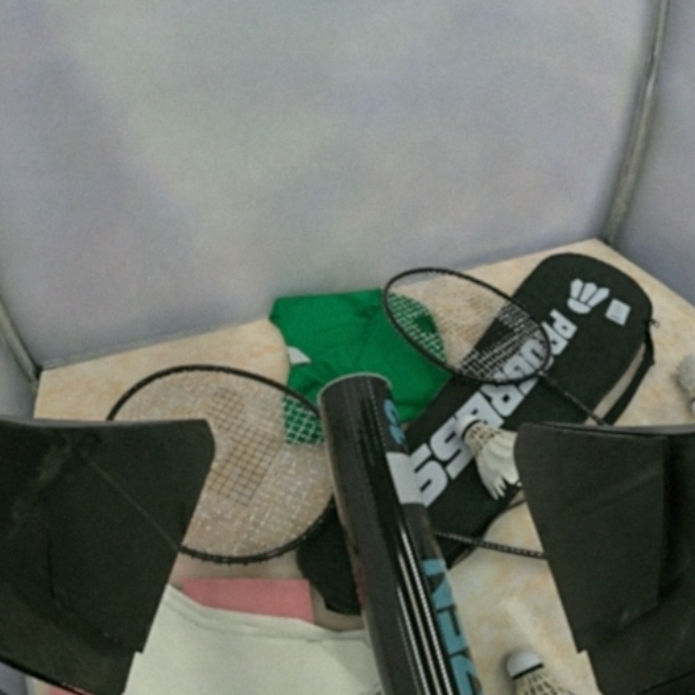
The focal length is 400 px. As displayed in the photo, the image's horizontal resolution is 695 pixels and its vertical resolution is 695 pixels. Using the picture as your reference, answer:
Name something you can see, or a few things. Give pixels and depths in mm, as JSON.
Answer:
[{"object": "pink cloth", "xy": [227, 592], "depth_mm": 291}, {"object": "black badminton racket", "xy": [160, 373], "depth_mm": 410}, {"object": "black shuttlecock tube", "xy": [371, 482], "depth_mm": 276}, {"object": "white shuttlecock", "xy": [526, 661], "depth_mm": 227}]

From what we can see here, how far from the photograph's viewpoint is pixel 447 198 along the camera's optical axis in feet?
1.916

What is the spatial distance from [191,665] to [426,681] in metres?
0.173

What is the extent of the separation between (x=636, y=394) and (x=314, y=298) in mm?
483

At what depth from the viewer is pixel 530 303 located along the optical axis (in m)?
0.559

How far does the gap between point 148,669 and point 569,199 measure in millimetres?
946

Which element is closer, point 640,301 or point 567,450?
point 567,450

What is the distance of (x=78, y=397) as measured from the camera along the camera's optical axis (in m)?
0.442

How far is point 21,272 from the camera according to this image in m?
0.402

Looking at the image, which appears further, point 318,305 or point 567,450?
point 318,305

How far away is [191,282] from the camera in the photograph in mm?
517

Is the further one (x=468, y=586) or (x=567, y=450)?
(x=468, y=586)

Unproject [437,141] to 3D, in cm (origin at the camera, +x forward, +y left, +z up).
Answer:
(51.0, -12.8, 29.1)

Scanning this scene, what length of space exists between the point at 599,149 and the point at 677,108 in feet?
0.715

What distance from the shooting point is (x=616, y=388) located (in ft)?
1.521

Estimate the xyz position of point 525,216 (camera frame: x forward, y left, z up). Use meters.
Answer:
(0.677, -0.336, 0.238)

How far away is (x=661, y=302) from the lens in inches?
23.92

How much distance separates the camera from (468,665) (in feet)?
0.655
